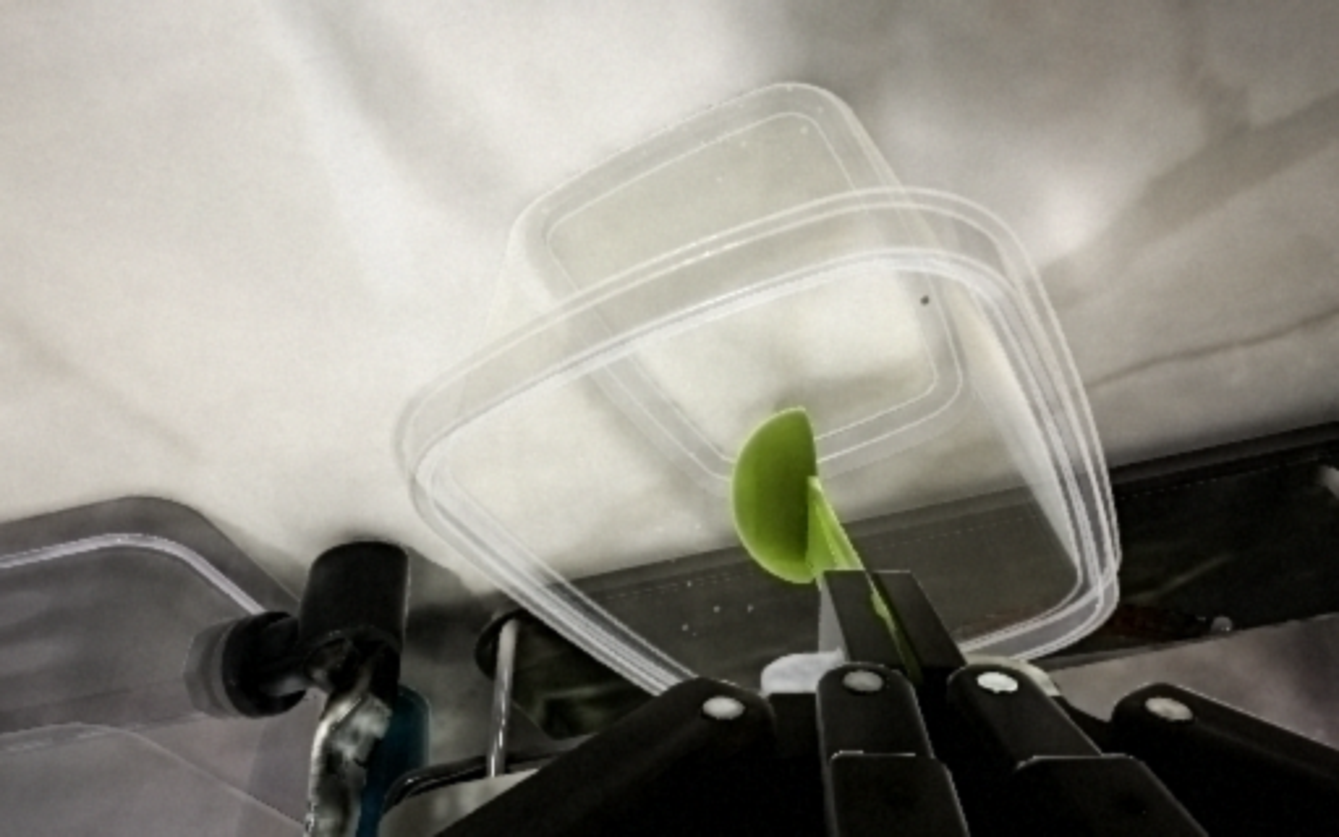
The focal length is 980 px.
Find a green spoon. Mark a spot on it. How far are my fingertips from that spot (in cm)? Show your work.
Where the fingertips would meet: at (861, 625), depth ~ 16.7 cm
Green spoon: at (770, 506), depth ~ 21.7 cm
Forward = object depth - fingertip depth = 21.7 - 16.7 = 5.0 cm
Right of the fingertips ~ -1.1 cm
Down from the fingertips ~ -1.6 cm
Total distance = sqrt(forward**2 + right**2 + down**2) = sqrt(5.0**2 + (-1.1)**2 + (-1.6)**2) = 5.4 cm
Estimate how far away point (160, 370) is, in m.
0.235
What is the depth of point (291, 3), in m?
0.169
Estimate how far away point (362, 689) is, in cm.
26.8
